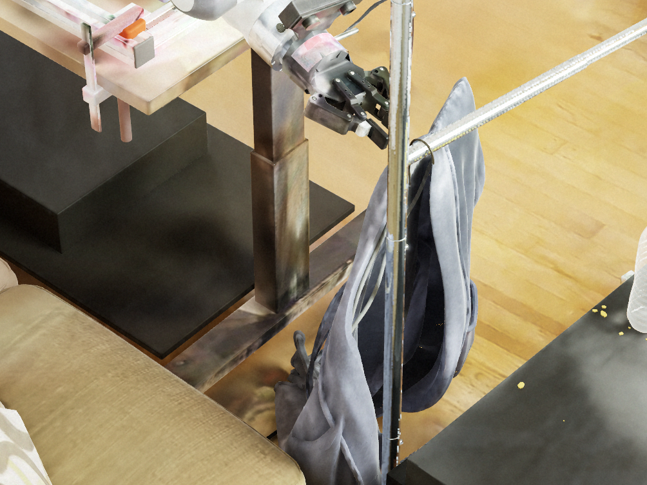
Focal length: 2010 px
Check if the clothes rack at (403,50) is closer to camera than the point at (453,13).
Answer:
Yes
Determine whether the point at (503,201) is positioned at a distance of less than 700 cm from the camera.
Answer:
Yes
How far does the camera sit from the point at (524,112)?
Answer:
About 386 cm
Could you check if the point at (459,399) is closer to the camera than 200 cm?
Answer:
No
